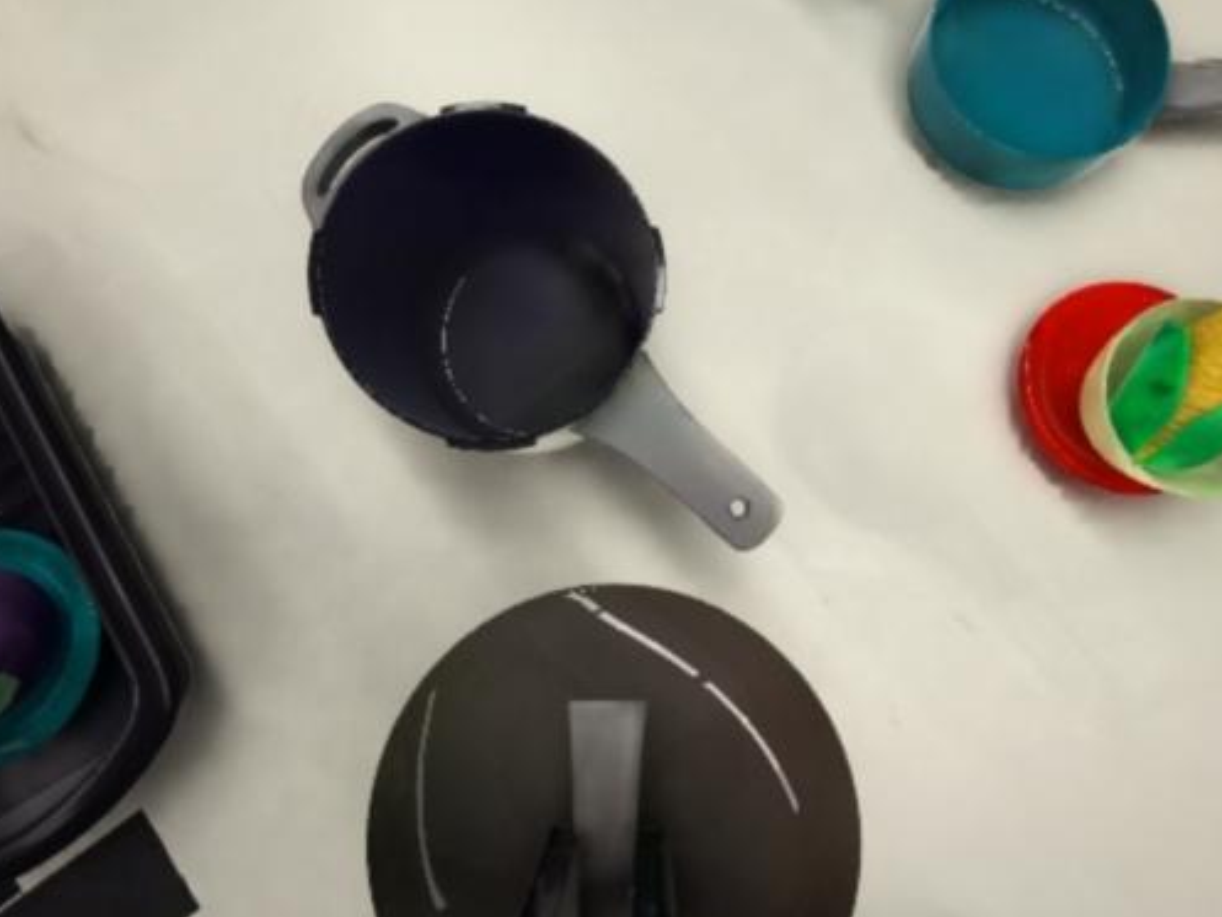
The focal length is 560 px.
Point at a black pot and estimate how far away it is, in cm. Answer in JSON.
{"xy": [458, 296], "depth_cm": 27.0}
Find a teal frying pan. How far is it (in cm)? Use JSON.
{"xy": [1058, 18], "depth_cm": 28.8}
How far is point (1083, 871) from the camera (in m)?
0.24
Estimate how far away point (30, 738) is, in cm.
23.3
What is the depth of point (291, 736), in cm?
24.8
